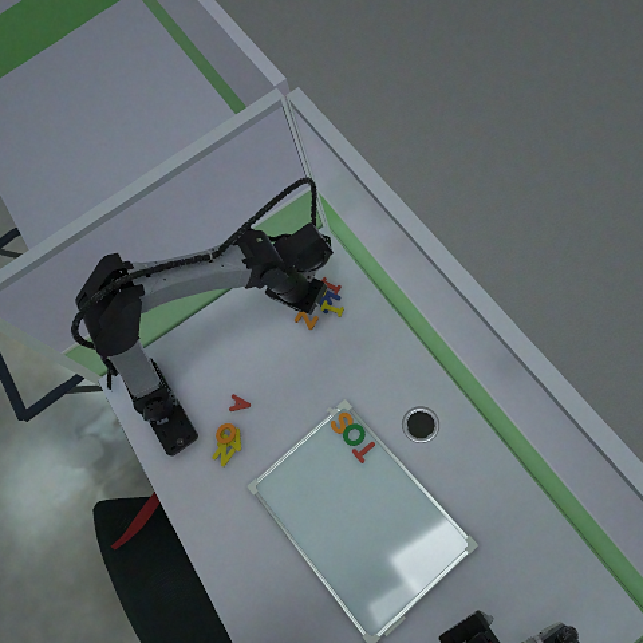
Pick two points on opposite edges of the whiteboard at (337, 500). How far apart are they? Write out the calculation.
Actual size ≈ 34.4 cm
Endpoints: (290, 448), (424, 595)
Size in pixels = sqrt((424 - 290)^2 + (595 - 448)^2) = 199 px
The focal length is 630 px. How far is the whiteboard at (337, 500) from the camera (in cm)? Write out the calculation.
Distance = focal length * actual size / size in pixels = 630 * 34.4 / 199 = 108.9 cm
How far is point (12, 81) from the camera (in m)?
1.717
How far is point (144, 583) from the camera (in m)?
1.150
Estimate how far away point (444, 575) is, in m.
1.062
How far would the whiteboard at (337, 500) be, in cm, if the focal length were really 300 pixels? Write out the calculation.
Distance = focal length * actual size / size in pixels = 300 * 34.4 / 199 = 51.9 cm
